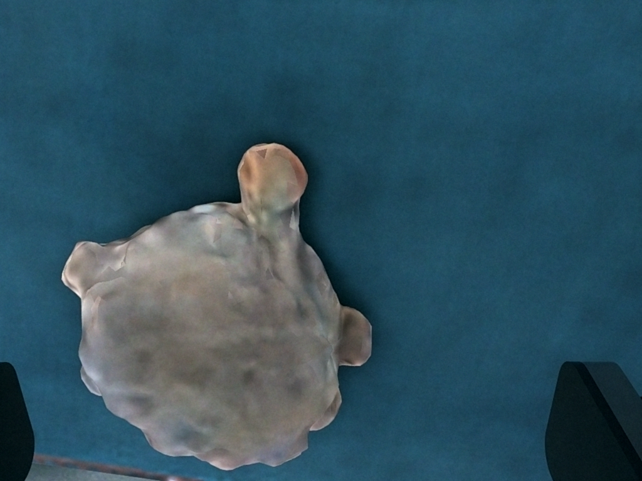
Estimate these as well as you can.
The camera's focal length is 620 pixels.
<question>Work out how far the spot at pixel x=174, y=273 is from the lumpy grey brown toy at pixel x=189, y=286. Reply in plain English.</question>
<answer>It's about 0.5 centimeters.</answer>
<question>Estimate depth: the spot at pixel x=174, y=389. Reply in plain English.</question>
<answer>That's 13.1 centimeters.</answer>
<question>What's the camera's distance to the spot at pixel x=236, y=292? Reply in plain English.</question>
<answer>Estimated at 13.3 centimeters.</answer>
